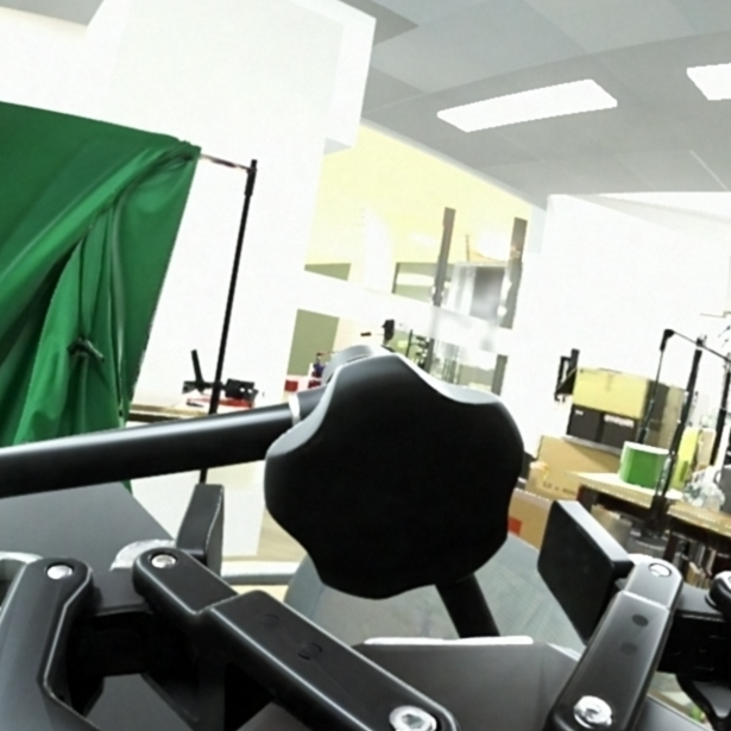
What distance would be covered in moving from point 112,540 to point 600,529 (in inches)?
23.57

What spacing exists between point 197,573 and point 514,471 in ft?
0.310

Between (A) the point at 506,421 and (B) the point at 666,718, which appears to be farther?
(A) the point at 506,421

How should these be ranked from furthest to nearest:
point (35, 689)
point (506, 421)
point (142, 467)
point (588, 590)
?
1. point (142, 467)
2. point (506, 421)
3. point (588, 590)
4. point (35, 689)

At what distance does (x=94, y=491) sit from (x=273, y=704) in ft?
2.625

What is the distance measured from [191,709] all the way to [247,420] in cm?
12.9

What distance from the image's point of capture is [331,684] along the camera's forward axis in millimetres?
73

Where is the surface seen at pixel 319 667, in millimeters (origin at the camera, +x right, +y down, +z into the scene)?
(-5, 39, 76)

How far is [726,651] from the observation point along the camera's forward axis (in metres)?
0.111

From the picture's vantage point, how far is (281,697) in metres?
0.075

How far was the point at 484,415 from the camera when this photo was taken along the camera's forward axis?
6.33 inches

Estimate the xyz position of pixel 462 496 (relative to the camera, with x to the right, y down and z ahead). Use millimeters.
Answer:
(27, 34, 165)

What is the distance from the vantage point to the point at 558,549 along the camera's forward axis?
0.501ft

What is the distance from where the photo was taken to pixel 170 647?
0.336ft

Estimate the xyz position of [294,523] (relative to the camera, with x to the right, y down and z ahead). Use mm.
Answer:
(-19, 42, 163)

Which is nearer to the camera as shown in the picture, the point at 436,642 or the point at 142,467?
the point at 436,642

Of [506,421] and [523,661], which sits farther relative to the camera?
[506,421]

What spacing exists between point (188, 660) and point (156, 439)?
0.120 m

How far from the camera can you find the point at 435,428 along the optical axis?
159 mm

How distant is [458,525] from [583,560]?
3.9 cm

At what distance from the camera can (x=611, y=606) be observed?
0.097 m

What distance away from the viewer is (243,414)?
0.220 meters

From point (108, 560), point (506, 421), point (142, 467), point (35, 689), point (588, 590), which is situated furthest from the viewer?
point (108, 560)
